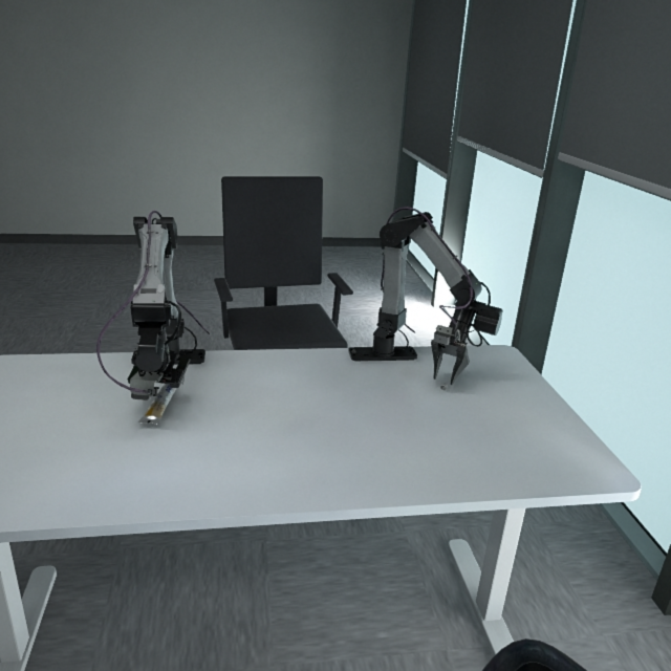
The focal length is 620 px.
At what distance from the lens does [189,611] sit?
1.90 m

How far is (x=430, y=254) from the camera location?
1655 millimetres

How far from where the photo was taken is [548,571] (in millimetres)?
2131

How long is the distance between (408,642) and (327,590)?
302 millimetres

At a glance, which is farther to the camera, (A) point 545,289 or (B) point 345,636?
(A) point 545,289

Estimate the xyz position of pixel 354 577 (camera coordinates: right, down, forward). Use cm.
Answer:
(6.4, 80.0, 206.4)

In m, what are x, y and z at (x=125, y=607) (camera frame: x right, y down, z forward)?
(-0.642, 0.831, 1.905)

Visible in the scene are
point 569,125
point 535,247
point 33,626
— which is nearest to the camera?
point 33,626

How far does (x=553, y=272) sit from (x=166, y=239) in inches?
77.52

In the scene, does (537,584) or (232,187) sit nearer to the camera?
(537,584)

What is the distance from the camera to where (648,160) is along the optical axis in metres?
2.05

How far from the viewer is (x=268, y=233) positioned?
2720 mm

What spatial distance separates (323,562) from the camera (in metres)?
2.12

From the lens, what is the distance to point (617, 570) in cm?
215.3

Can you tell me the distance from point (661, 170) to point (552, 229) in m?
0.79

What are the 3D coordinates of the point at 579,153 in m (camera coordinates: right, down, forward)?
(0.963, -0.719, 2.463)

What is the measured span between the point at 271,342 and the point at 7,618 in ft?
4.16

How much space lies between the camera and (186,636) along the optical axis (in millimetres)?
1823

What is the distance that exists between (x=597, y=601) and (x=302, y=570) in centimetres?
96.5

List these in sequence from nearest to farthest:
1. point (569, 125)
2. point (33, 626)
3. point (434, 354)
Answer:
point (434, 354) < point (33, 626) < point (569, 125)

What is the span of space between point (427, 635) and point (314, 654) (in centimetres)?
34.6

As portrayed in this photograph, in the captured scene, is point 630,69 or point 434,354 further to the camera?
point 630,69

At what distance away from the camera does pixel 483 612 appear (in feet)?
6.25
